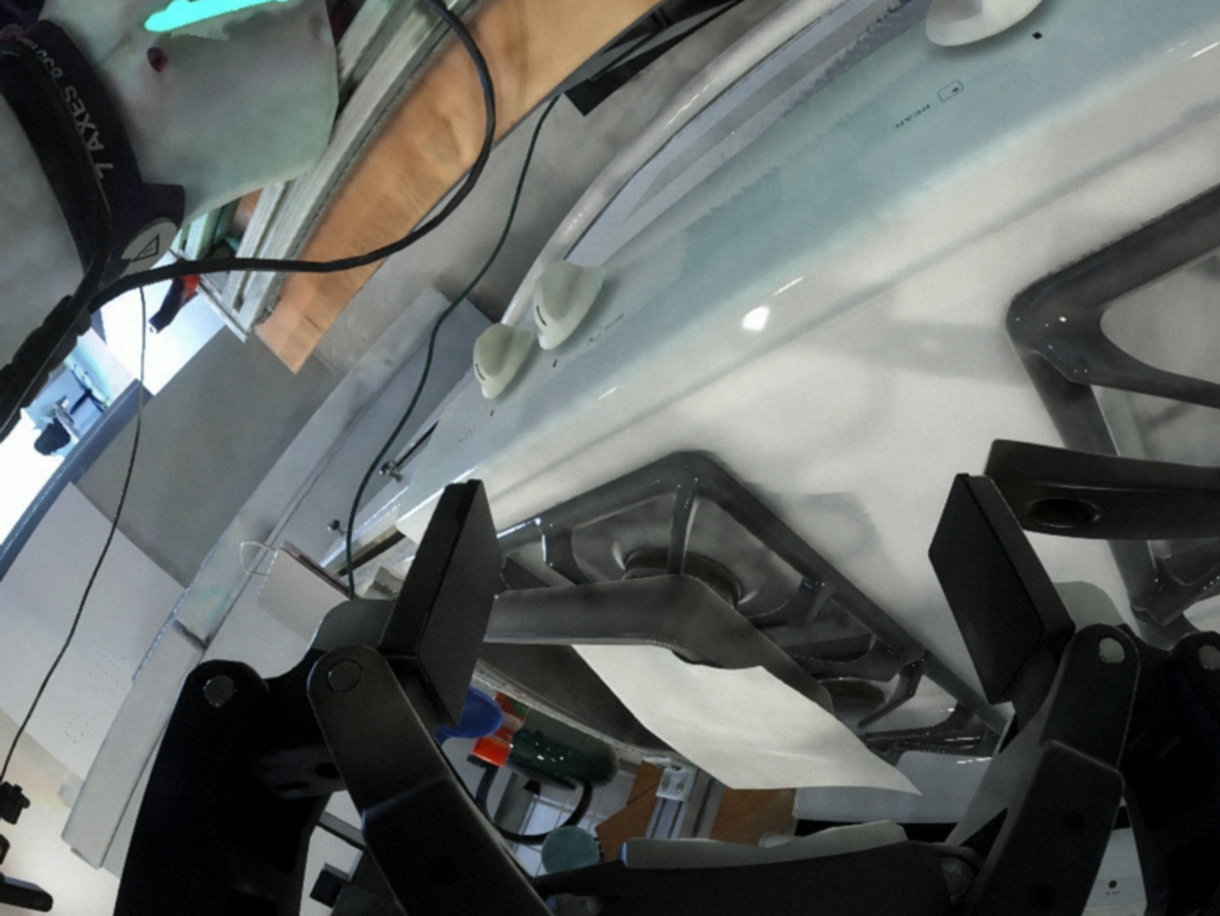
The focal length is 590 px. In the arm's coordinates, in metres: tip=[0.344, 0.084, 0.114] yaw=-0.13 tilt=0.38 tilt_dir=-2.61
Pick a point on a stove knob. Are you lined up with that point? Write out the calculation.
Stove knob: pixel (496, 365)
Spot straight below the gripper: (798, 221)
Gap right in the image ≈ -0.171 m
Gap up in the image ≈ -0.141 m
Image right, in the arm's axes = (cos(yaw), sin(yaw)) = (cos(-0.13), sin(-0.13)) = (0.992, -0.130)
Image up, in the arm's axes = (-sin(yaw), cos(yaw)) = (0.130, 0.992)
Move = gap right × image right + gap up × image up = -0.171 × (0.992, -0.130) + (-0.141) × (0.130, 0.992) = (-0.188, -0.118) m
Goal = tip + move = (0.344, 0.084) + (-0.188, -0.118) = (0.156, -0.034) m
Length of the move = √((-0.188)² + (-0.118)²) = 0.222 m
Lined up (within 0.02 m)? 0.222 ≥ 0.02, so no
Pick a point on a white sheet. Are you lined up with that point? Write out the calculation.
White sheet: pixel (668, 695)
Spot straight below the gripper: (798, 221)
Gap right in the image ≈ -0.019 m
Gap up in the image ≈ -0.240 m
Image right, in the arm's axes = (cos(yaw), sin(yaw)) = (cos(-0.13), sin(-0.13)) = (0.992, -0.130)
Image up, in the arm's axes = (-sin(yaw), cos(yaw)) = (0.130, 0.992)
Move = gap right × image right + gap up × image up = -0.019 × (0.992, -0.130) + (-0.240) × (0.130, 0.992) = (-0.050, -0.236) m
Goal = tip + move = (0.344, 0.084) + (-0.050, -0.236) = (0.294, -0.152) m
Length of the move = √((-0.050)² + (-0.236)²) = 0.241 m
Lined up (within 0.02 m)? 0.241 ≥ 0.02, so no
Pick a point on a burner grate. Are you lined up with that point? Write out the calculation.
Burner grate: pixel (632, 492)
Spot straight below the gripper: (798, 221)
Gap right in the image ≈ -0.059 m
Gap up in the image ≈ -0.144 m
Image right, in the arm's axes = (cos(yaw), sin(yaw)) = (cos(-0.13), sin(-0.13)) = (0.992, -0.130)
Image up, in the arm's axes = (-sin(yaw), cos(yaw)) = (0.130, 0.992)
Move = gap right × image right + gap up × image up = -0.059 × (0.992, -0.130) + (-0.144) × (0.130, 0.992) = (-0.077, -0.135) m
Goal = tip + move = (0.344, 0.084) + (-0.077, -0.135) = (0.267, -0.051) m
Length of the move = √((-0.077)² + (-0.135)²) = 0.155 m
Lined up (within 0.02 m)? 0.155 ≥ 0.02, so no
